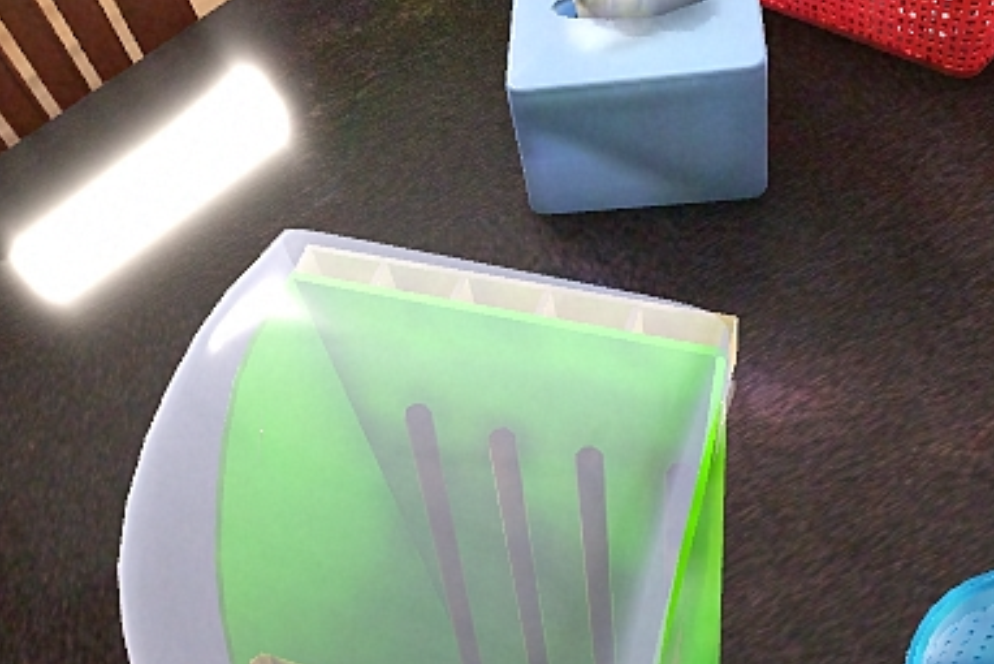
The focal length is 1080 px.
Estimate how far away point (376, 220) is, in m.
0.648
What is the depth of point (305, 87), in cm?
73.8
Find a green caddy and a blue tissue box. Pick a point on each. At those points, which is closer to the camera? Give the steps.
Green caddy: at (409, 480), depth ~ 18.6 cm
Blue tissue box: at (607, 102), depth ~ 55.8 cm
Compare the depths: 18.6 < 55.8
Closer to the camera: green caddy
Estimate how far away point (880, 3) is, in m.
0.641
